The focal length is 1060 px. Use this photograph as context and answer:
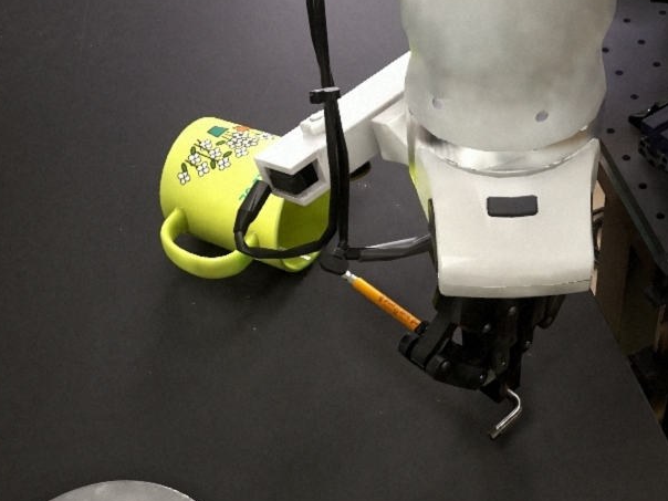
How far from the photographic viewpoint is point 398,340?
684 mm

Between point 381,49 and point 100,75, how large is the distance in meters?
0.242

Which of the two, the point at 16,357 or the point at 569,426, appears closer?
the point at 569,426

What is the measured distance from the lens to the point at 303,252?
48.6cm

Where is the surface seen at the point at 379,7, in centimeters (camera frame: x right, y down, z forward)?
(4.1, -21.5, 93.6)

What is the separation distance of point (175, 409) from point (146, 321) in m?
0.079

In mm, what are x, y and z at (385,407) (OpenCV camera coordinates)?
(32, 96, 650)

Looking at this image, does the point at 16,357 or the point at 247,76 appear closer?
the point at 16,357

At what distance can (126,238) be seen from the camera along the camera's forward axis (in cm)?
77.5

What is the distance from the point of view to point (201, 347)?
0.698 meters

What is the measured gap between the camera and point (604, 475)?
0.603 meters

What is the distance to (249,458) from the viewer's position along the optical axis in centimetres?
63.7

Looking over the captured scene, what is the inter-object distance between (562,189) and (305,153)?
131mm

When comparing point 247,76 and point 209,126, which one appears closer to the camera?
point 209,126

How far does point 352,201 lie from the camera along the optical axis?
0.775m

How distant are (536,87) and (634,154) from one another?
36.2 cm

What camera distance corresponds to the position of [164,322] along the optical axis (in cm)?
71.7

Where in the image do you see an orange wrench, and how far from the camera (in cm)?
(404, 320), 67.1 cm
